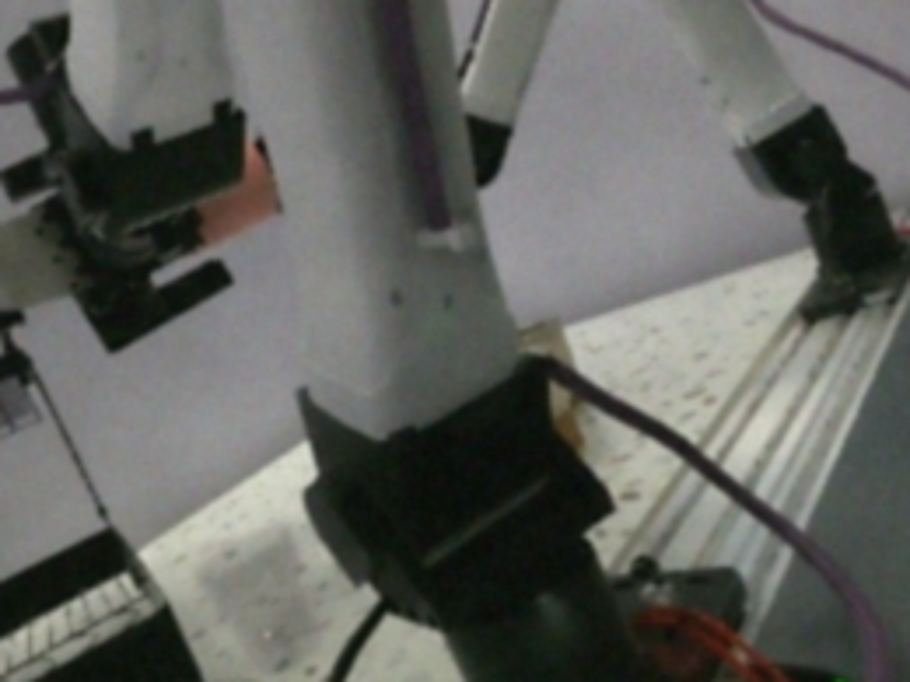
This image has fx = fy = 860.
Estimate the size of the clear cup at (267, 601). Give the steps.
Real span: about 8.8 cm
Edges: (238, 542), (299, 664)
Span in the image = sqrt((299 - 238)^2 + (664 - 542)^2) = 136 px
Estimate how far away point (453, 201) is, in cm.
25.2
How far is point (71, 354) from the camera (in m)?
1.077
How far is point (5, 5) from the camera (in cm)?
113.0
